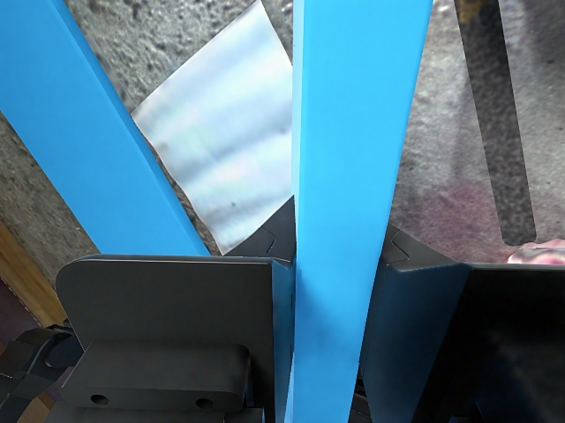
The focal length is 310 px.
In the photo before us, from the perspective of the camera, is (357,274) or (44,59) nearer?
(357,274)

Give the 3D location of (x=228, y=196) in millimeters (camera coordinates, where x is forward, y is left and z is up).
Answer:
(342, 59, 17)

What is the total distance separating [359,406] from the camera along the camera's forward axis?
26.4 cm

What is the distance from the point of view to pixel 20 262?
0.577 meters

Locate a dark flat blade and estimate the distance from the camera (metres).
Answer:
(485,68), 0.217 metres

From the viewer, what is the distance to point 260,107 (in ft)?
0.927

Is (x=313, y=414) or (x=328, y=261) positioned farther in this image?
(x=313, y=414)

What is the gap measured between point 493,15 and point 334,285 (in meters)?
0.233

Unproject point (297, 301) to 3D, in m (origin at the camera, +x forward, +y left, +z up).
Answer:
(0.072, -0.003, -0.021)

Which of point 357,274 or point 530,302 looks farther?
point 357,274

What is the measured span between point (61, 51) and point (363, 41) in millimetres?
396

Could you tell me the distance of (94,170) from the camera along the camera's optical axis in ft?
1.281

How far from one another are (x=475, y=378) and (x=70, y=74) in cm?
42.2

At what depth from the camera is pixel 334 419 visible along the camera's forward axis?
9.5 centimetres

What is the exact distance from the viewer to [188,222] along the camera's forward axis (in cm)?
38.8

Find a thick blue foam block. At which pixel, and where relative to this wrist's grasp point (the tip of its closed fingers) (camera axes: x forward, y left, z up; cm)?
(335, 262), offset (-4.8, 0.1, -1.2)

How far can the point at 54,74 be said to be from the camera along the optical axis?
0.343 m

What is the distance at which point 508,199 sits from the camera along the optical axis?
249 mm

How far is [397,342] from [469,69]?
0.762 feet
